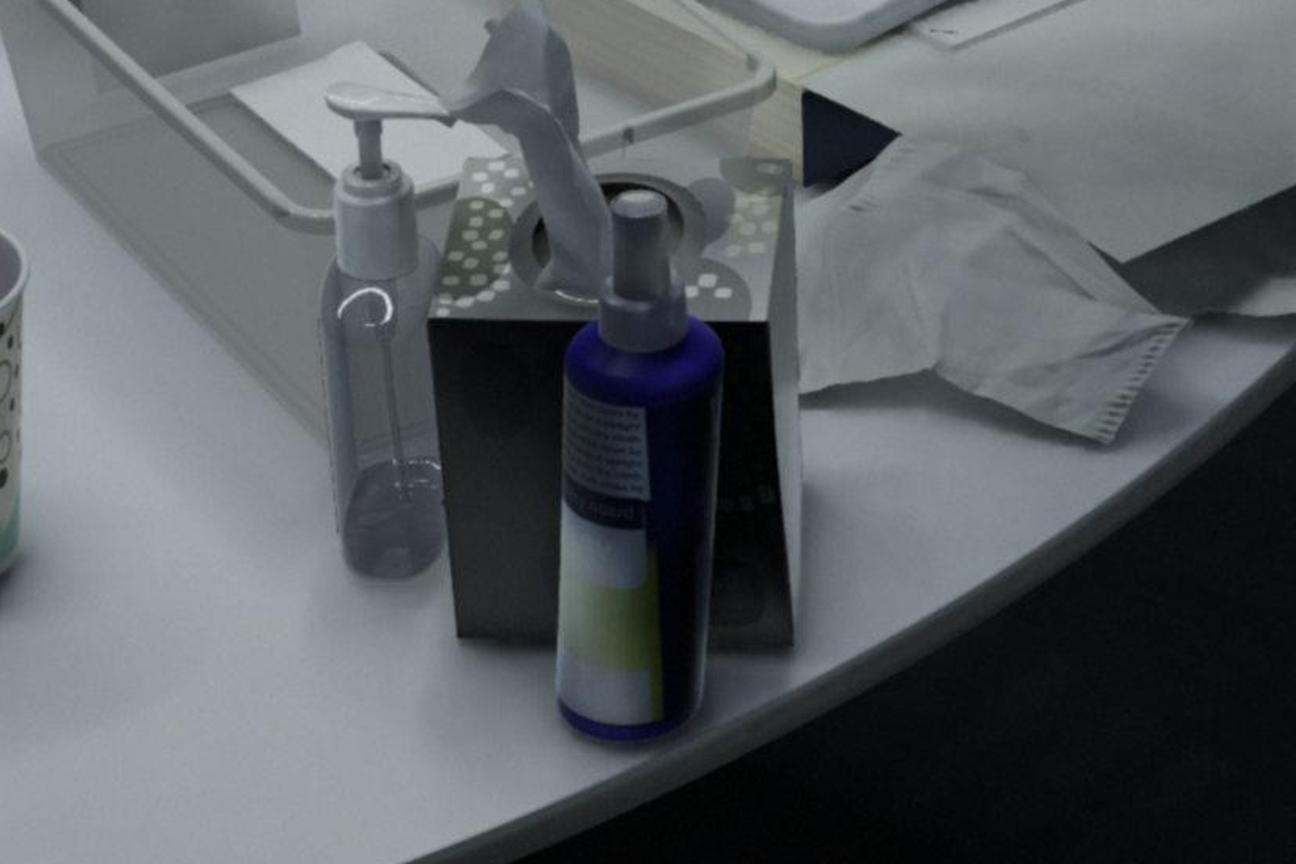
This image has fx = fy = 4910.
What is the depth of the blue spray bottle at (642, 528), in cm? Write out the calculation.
Actual span: about 4.9 cm
Endpoints: (562, 526), (713, 530)
Apparent span = sqrt((713 - 562)^2 + (530 - 526)^2) = 151 px
Distance = focal length * actual span / apparent span = 4910 * 4.9 / 151 = 159.3 cm
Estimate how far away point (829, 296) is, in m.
1.810
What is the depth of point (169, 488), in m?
1.764
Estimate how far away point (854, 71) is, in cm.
191.5
